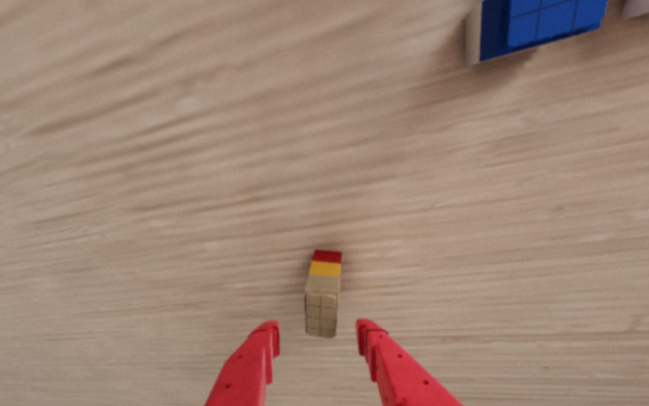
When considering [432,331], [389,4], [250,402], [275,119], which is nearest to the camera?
[250,402]

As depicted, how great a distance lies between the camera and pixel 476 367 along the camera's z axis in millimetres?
149

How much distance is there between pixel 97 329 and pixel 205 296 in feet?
0.447

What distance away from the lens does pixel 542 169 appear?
89 millimetres

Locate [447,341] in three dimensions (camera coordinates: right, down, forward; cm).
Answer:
(8.4, 9.4, 14.1)

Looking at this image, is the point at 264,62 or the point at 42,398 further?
the point at 42,398

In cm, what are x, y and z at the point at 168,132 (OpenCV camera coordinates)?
(-7.6, -3.4, 10.3)

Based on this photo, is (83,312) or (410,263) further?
(83,312)

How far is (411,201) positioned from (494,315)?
3.75 inches

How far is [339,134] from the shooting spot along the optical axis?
0.305 feet

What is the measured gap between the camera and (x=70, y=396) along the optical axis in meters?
0.276

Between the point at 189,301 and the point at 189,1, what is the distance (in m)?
0.176

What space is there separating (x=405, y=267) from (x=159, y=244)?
0.506ft

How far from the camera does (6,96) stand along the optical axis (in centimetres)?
10.5

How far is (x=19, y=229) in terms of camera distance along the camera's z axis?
14.7cm

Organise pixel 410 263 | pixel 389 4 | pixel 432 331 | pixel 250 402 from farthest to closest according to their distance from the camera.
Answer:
pixel 432 331 > pixel 410 263 > pixel 389 4 > pixel 250 402

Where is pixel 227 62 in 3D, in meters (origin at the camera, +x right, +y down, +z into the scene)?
(-0.040, -0.058, 0.087)

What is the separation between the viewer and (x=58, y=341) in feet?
0.699

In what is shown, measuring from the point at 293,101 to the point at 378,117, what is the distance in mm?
37

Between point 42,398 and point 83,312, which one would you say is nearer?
point 83,312

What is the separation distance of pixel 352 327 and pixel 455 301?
0.226 ft

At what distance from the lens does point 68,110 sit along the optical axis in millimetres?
105

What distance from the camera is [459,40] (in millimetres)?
74
